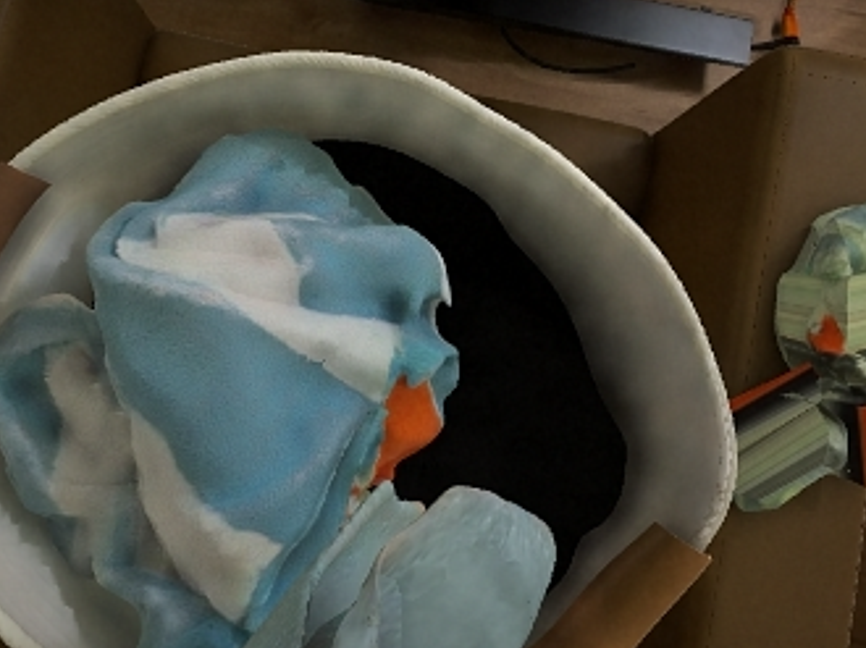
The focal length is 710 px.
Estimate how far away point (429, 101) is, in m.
0.40
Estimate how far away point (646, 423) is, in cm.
45.5
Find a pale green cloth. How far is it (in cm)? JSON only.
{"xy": [783, 423], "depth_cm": 43.4}
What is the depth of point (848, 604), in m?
0.46
